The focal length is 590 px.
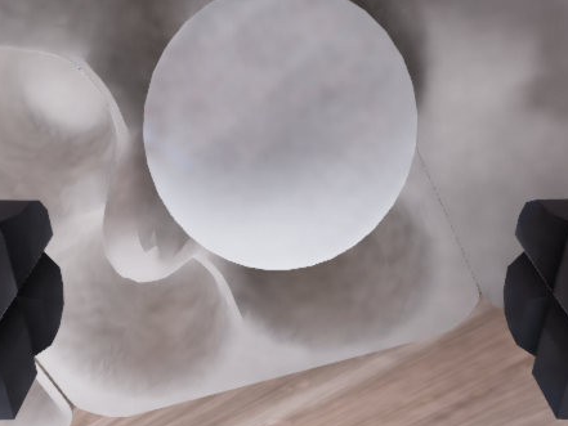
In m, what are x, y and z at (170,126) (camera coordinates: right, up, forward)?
(-0.015, 0.011, 0.078)

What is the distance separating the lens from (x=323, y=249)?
0.267 ft

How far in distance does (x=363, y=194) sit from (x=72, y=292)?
9.6cm

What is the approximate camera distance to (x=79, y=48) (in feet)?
0.343

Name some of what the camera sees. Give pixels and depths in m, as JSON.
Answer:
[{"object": "white egg", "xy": [255, 167], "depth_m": 0.072}]

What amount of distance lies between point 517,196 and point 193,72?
63 mm

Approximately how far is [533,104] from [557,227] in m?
0.041

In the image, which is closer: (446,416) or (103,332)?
(103,332)

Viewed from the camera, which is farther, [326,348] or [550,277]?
[326,348]

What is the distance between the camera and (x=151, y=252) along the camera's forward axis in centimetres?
9.9

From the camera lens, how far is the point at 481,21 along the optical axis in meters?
0.091

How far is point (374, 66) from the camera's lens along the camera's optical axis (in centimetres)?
8.0

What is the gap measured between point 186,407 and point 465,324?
0.093 m

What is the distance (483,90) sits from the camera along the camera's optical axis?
9.8 centimetres

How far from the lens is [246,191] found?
0.073m

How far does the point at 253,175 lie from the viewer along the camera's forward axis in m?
0.072

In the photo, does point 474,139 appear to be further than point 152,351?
No

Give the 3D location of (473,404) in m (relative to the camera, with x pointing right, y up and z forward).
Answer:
(0.059, -0.060, 0.187)
